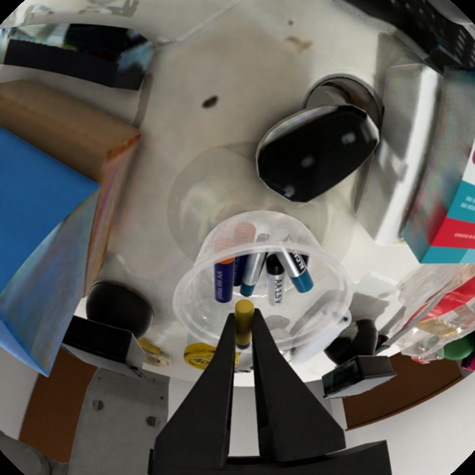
**Left or right of the claw is the white box at (x=407, y=156)?**
Right, no doubt.

**From fingertips to the battery at (x=226, y=267), what's the distance?**
My estimate: 31 mm.

**Quick check: fingertips to the white box at (x=407, y=156), along the approach axis, how far?**
16 mm forward.

**Along the approach axis, how far is the black rounded gadget at (x=310, y=155) ahead of the jaws?**
The black rounded gadget at (x=310, y=155) is 35 mm ahead.

